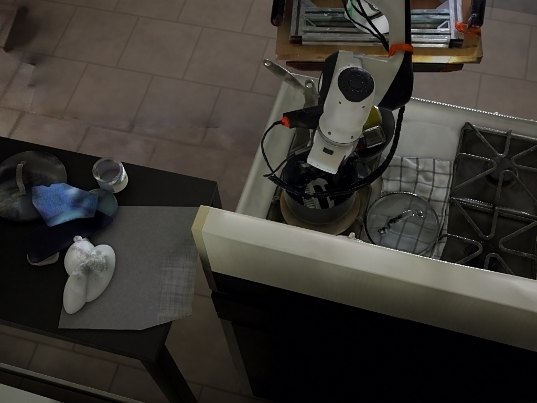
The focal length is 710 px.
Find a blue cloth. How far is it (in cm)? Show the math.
Position in the image: (56, 205)
Edges: (35, 207), (97, 199)
Size in pixels = √((97 - 35)² + (207 - 199)²) = 63 px
Actual size ≈ 16.3 cm
Distance = focal length · actual size / size in pixels = 710 · 16.3 / 63 = 183.7 cm
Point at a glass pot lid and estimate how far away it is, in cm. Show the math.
Position in the image: (399, 224)
Edges: (366, 212), (439, 230)
Size in pixels = √((439 - 366)² + (230 - 212)²) = 75 px
Actual size ≈ 16.8 cm
Distance = focal length · actual size / size in pixels = 710 · 16.8 / 75 = 159.0 cm
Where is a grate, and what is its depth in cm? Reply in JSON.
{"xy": [508, 139], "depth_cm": 168.6}
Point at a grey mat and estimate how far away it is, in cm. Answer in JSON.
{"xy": [161, 268], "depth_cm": 179.7}
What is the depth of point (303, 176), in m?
1.495
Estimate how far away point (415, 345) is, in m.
1.524
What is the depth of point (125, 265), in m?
1.807
